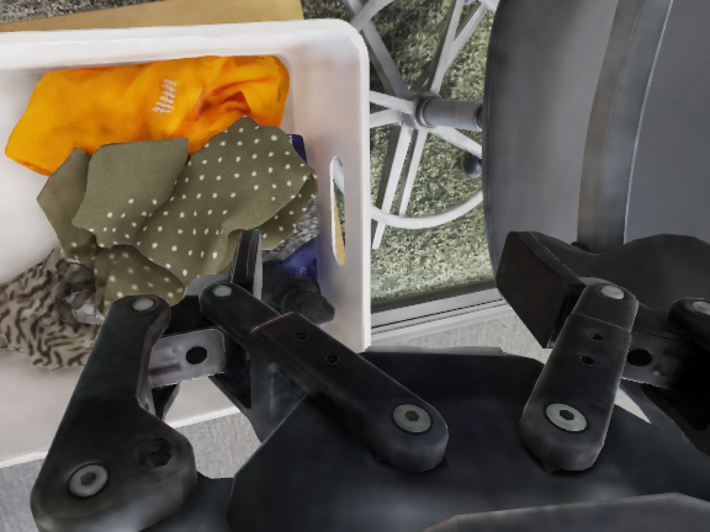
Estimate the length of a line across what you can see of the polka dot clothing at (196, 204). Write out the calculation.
True span ≈ 19.3 cm
Edge pixels: (81, 228), (316, 180)
Span in the image = sqrt((316 - 81)^2 + (228 - 180)^2) = 240 px
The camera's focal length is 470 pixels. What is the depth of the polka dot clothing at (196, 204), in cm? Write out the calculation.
Distance = focal length * true span / span in the image = 470 * 19.3 / 240 = 37.8 cm
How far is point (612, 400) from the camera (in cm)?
8.1
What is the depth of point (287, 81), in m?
0.410
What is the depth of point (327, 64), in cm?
37.7
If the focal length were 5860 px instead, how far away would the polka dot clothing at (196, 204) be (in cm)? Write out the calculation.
Distance = focal length * true span / span in the image = 5860 * 19.3 / 240 = 471.2 cm
